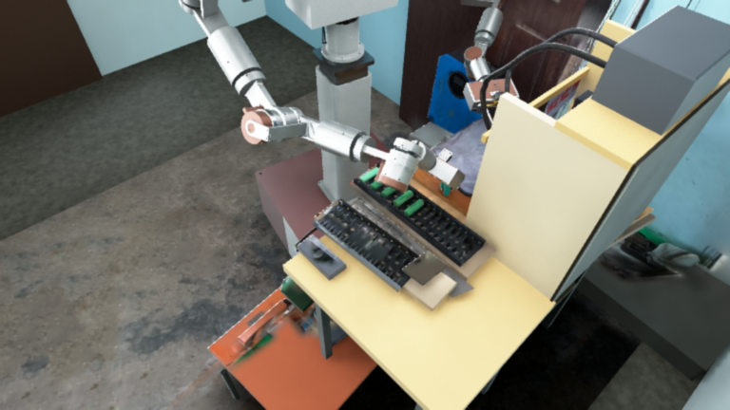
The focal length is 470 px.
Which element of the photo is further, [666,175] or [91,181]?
[91,181]

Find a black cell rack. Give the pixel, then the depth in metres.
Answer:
(436, 222), 1.260 metres

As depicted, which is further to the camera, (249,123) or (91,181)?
(91,181)

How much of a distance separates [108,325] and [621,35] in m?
2.011

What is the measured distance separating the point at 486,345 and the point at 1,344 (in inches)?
72.96

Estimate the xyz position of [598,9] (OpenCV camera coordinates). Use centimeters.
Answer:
(79.8, -66.8, 162.3)

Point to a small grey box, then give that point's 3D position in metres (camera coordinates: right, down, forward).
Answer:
(312,249), at (-0.136, 0.114, 1.220)

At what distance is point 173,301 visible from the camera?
196.5cm

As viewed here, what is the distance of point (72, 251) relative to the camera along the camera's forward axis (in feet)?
6.953

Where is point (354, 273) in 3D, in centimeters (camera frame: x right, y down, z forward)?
(-2.8, 17.4, 119.9)

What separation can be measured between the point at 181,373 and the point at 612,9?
6.652 ft

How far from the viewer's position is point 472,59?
158.6 centimetres

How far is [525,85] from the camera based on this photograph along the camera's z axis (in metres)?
1.913

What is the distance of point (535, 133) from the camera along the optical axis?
939 millimetres

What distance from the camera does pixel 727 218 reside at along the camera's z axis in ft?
5.593

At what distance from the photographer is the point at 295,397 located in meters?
1.466

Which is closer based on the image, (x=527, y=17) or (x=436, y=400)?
(x=436, y=400)

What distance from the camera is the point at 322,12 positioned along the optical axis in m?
1.278

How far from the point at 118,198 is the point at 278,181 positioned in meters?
0.908
